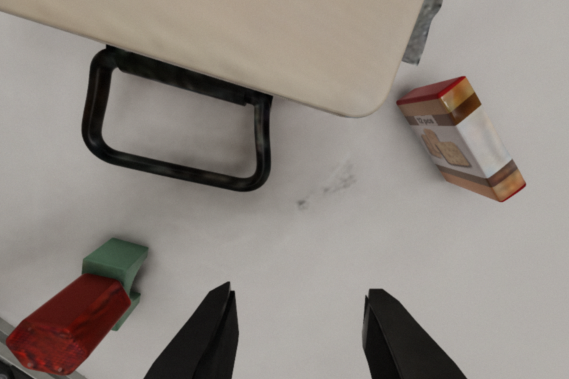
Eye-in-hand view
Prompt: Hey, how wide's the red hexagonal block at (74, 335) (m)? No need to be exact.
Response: 0.04 m

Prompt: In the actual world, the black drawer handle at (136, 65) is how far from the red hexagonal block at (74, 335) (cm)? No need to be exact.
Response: 15 cm

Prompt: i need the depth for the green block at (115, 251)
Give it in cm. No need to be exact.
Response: 17 cm

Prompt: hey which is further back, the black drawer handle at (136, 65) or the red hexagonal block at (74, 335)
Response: the red hexagonal block

